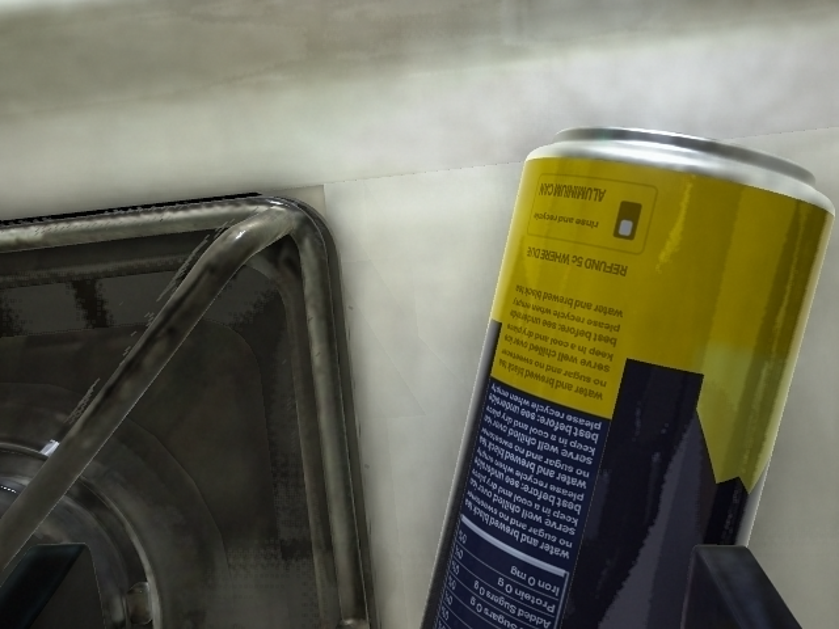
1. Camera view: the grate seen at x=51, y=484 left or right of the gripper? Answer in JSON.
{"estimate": "left"}
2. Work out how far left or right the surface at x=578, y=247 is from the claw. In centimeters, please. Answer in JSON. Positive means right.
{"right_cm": 3.1}
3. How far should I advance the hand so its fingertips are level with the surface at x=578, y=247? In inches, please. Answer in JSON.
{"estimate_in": 1.1}
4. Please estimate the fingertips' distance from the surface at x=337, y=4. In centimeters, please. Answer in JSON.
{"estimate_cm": 12.2}
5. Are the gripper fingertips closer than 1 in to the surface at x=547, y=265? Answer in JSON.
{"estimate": false}
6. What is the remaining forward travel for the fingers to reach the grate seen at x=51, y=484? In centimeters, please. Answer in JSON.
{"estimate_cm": 4.1}
